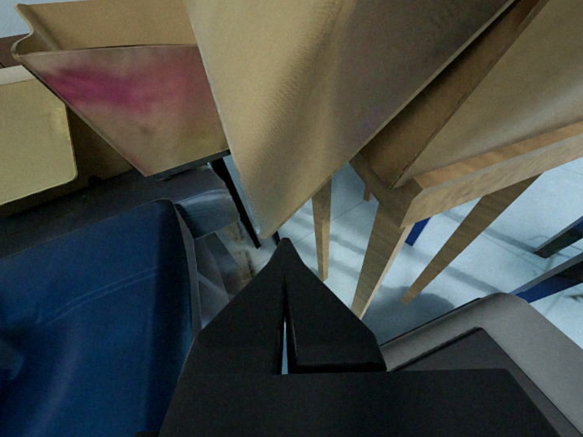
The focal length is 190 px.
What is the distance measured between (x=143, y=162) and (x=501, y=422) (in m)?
0.470

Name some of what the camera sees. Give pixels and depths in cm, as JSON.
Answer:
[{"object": "blue stool", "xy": [580, 263], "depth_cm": 37.2}, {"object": "black stool", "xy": [214, 161], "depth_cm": 47.0}]

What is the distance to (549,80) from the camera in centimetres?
7.0

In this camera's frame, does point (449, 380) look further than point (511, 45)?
No

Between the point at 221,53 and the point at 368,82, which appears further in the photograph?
the point at 221,53

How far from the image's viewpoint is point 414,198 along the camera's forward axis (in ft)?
0.420

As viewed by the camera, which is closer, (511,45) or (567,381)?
(511,45)

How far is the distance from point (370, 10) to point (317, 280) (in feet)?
0.348

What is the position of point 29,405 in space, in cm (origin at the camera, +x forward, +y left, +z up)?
(17.2, 23.0, -16.4)

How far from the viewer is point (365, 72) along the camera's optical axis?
0.077m

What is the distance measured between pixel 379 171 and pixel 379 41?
0.076m

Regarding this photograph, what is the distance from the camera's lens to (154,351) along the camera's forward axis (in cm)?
16.8

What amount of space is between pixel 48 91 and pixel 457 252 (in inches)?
29.87

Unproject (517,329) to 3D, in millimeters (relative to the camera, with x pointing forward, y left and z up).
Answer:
(341, -408, -199)

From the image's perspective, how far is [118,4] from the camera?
379 mm

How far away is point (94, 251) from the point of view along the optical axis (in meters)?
0.259

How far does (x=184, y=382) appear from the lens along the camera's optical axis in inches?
1.49

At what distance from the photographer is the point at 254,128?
134 millimetres
